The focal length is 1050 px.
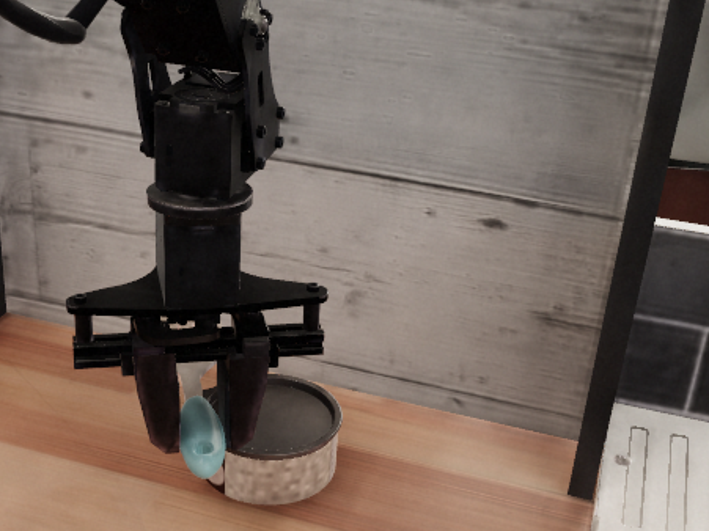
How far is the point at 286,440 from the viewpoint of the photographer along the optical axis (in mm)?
465

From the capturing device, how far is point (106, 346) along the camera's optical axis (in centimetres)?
39.8

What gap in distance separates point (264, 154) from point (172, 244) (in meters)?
0.048

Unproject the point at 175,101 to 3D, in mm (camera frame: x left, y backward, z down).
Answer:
(62, -364, -57)

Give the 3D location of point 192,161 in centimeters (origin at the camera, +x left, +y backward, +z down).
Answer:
(5.8, -37.2, -3.7)

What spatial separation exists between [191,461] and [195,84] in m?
0.146

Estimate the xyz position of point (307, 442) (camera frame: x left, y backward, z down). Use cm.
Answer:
(2.1, -46.5, 7.9)

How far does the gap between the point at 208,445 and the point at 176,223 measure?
0.094 meters

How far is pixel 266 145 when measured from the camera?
0.391m

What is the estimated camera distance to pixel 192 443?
0.415 meters

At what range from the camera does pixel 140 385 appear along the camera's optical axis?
0.401 meters

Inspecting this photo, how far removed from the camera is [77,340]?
39.8 centimetres

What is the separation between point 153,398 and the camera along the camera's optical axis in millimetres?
405

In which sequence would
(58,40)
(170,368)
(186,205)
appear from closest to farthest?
(58,40), (186,205), (170,368)

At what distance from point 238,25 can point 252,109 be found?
0.030 m

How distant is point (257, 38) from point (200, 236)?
0.245 ft

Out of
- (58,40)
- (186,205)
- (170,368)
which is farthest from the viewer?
(170,368)

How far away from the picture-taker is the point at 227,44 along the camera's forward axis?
34.3cm

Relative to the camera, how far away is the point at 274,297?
1.339 feet

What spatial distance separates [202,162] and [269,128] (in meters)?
0.033

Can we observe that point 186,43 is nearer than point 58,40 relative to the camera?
No

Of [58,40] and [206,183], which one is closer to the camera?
[58,40]
